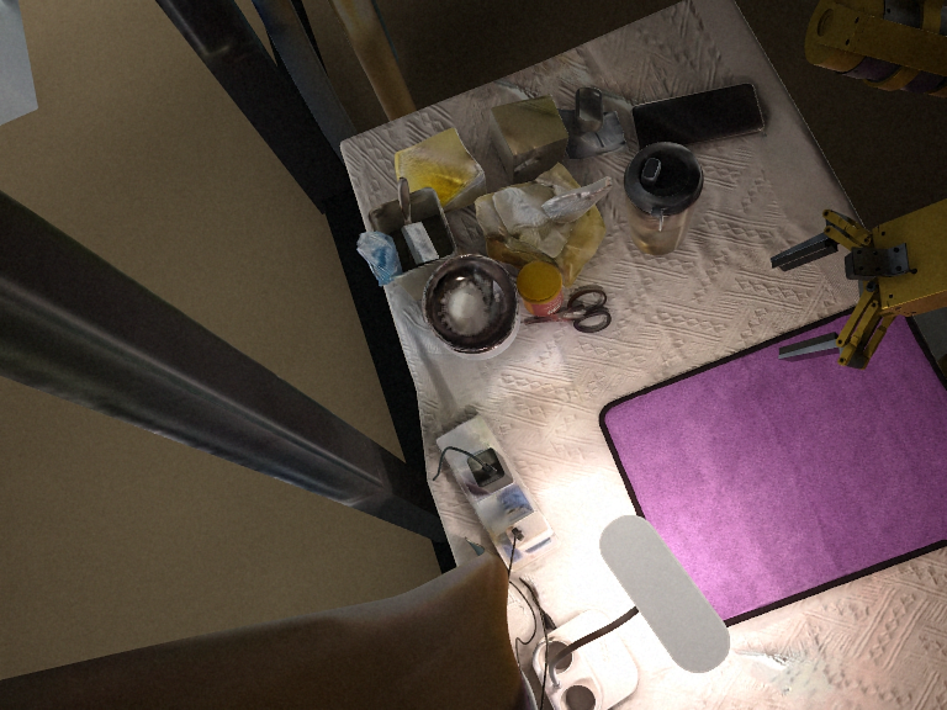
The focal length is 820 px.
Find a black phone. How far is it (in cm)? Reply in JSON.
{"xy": [697, 112], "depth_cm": 112.0}
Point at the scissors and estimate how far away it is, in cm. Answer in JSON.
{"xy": [567, 316], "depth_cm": 107.3}
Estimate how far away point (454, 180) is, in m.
1.09
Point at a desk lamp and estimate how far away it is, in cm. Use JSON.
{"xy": [644, 561], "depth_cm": 73.7}
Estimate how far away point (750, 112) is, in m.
1.11
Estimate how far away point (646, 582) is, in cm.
73.2
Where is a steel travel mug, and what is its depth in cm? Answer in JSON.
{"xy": [645, 227], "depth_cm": 98.6}
